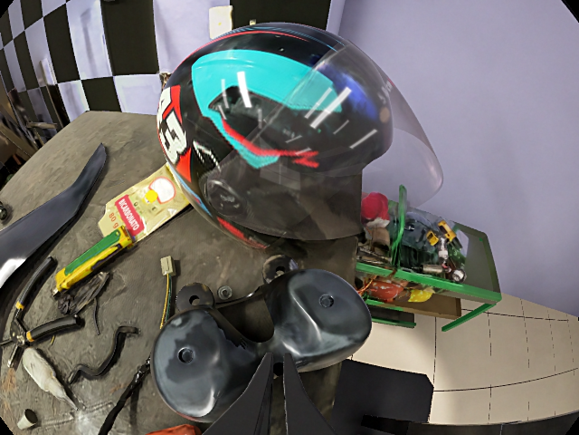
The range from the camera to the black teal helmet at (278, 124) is 14.6 cm.
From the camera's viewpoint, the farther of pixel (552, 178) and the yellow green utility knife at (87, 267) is pixel (552, 178).
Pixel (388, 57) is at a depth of 72.9 cm.
